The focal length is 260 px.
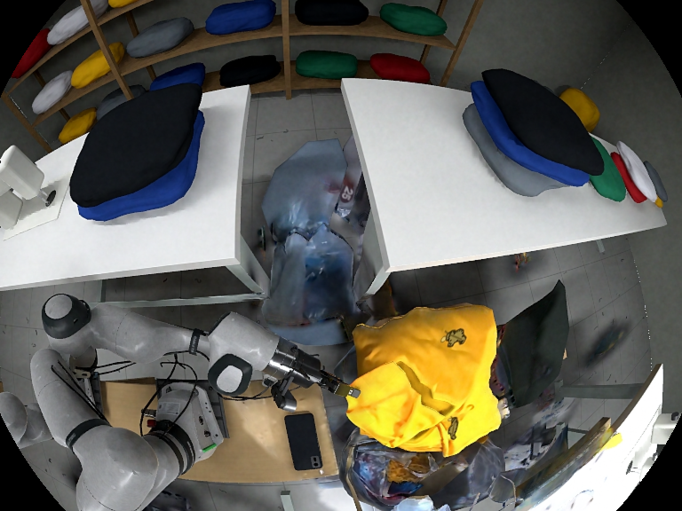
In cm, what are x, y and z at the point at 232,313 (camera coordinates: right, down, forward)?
(-21.9, 11.7, 48.2)

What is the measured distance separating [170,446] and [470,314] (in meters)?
0.814

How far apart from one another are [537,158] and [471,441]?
2.555 ft

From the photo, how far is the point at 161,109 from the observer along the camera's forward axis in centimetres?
39.2

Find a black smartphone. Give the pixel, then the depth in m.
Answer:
(302, 427), 0.557 m

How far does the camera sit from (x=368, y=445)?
64.6 cm

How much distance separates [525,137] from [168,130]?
0.717m

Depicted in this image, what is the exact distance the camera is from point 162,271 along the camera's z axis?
447 mm

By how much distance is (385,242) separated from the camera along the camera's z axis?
48.3 cm

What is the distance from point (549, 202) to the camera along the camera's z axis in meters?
0.585

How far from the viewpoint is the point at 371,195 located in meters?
0.534

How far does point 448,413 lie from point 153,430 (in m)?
0.697

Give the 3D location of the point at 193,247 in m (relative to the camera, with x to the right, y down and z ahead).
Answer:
(-0.285, -0.016, 0.443)

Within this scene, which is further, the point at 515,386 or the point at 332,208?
the point at 332,208

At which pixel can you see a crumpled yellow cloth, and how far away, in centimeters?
[395,412], 52.9 centimeters

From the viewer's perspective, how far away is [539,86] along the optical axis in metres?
0.478

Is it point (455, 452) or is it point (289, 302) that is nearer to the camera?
point (455, 452)

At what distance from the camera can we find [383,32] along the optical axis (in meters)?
1.251

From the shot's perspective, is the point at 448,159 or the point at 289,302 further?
the point at 289,302

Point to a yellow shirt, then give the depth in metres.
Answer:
(479,422), 0.544 metres
